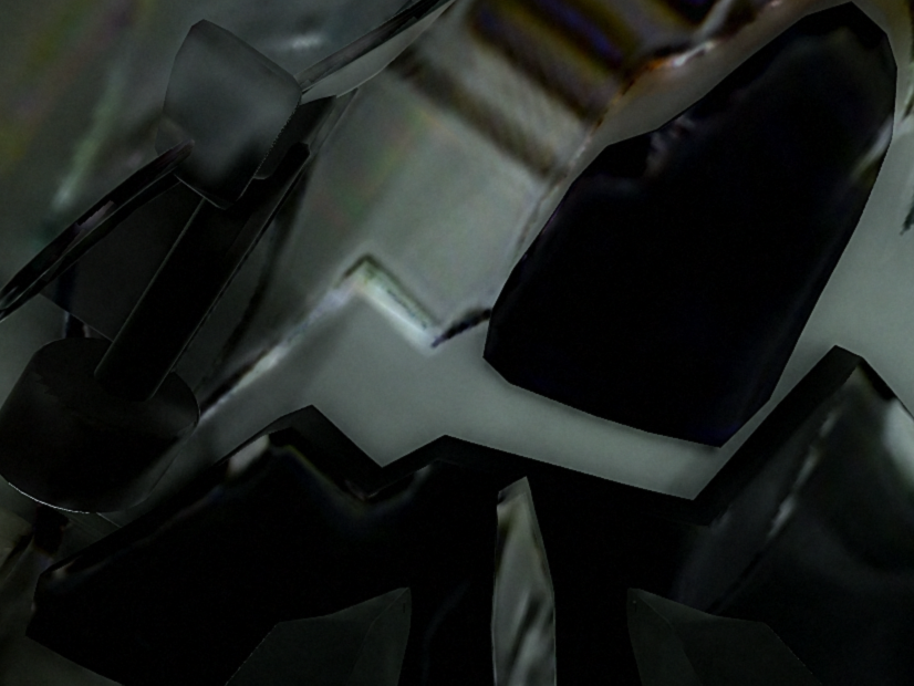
(1) Robot, how far are your fingertips from pixel (x=45, y=536)?
Solution: It measures 100 mm.
(2) Compute the distance from the fingertips to pixel (x=380, y=565).
Solution: My estimate: 27 mm.
(3) You're trying to reach pixel (x=14, y=601). Move left or right?
Solution: Hmm, left.
(4) What is the depth value of pixel (x=14, y=601)?
Solution: That's 141 mm.
